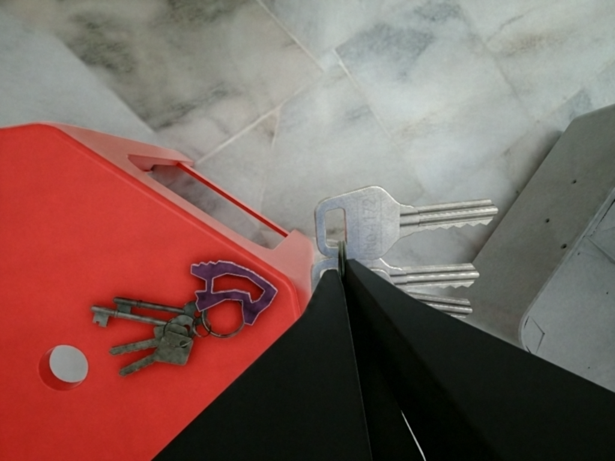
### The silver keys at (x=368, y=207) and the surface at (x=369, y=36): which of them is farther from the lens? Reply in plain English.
The surface at (x=369, y=36) is the farther one.

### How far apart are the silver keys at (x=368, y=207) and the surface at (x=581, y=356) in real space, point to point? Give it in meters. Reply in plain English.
Around 0.591 m, point to point.

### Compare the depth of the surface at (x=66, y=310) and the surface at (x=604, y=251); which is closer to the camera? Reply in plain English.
The surface at (x=66, y=310) is closer.

